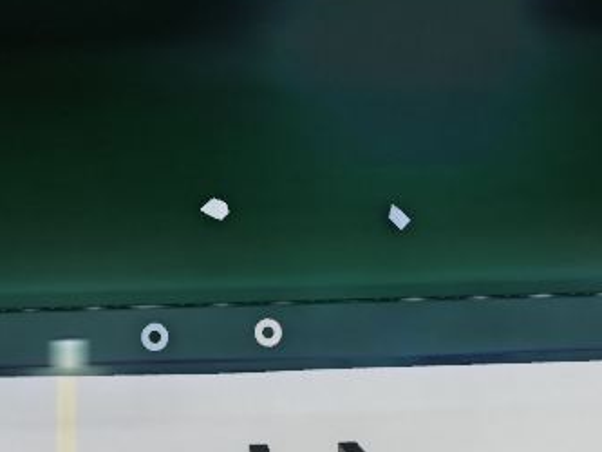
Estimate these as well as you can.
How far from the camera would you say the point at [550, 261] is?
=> 29.5 centimetres
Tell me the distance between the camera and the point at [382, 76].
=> 27.5 centimetres
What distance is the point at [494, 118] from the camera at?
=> 29.2 centimetres
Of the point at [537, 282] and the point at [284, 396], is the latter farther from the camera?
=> no
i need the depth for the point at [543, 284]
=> 29.3 centimetres
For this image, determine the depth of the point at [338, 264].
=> 26.2 centimetres
